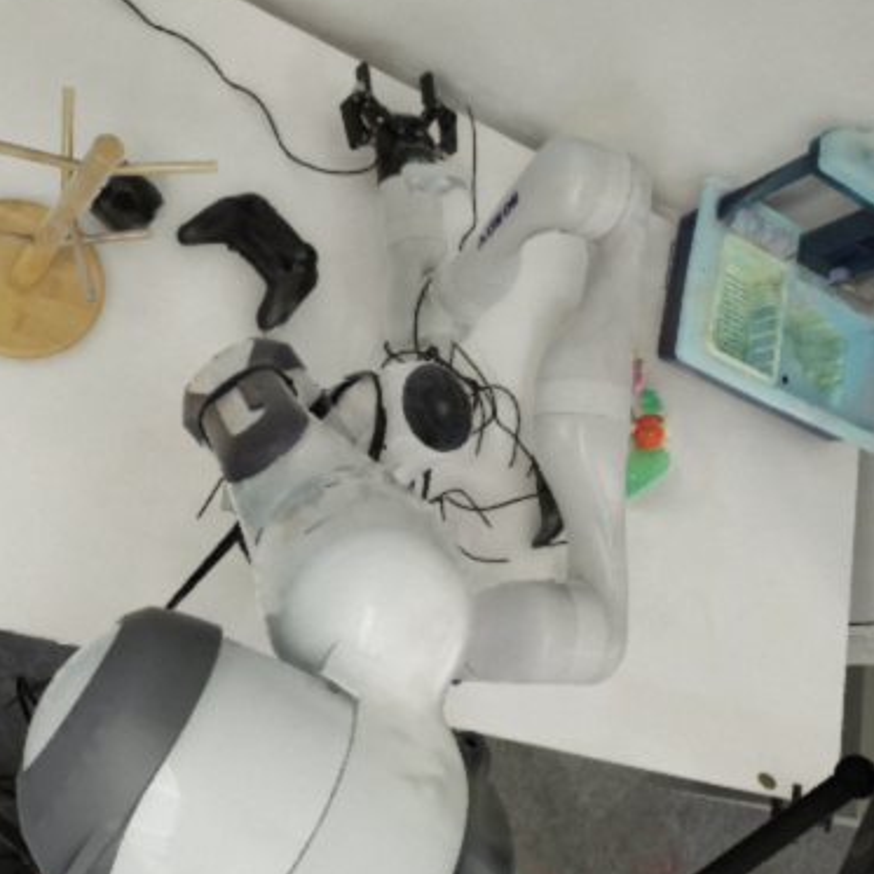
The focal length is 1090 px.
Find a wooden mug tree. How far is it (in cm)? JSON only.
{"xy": [52, 277], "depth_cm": 109.7}
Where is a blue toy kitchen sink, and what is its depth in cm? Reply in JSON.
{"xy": [830, 397], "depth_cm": 166.7}
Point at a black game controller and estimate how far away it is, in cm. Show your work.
Location: (287, 263)
Endpoints: (209, 206), (301, 304)
Apparent span = √((301 - 209)² + (304 - 206)²) = 134 px
Physical span ≈ 14.3 cm
Distance = focal length · physical span / apparent span = 1090 · 14.3 / 134 = 116.3 cm
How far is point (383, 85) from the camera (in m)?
1.368
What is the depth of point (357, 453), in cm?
62.5
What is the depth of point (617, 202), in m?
1.009
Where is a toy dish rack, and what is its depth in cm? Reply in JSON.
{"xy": [741, 270], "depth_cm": 154.5}
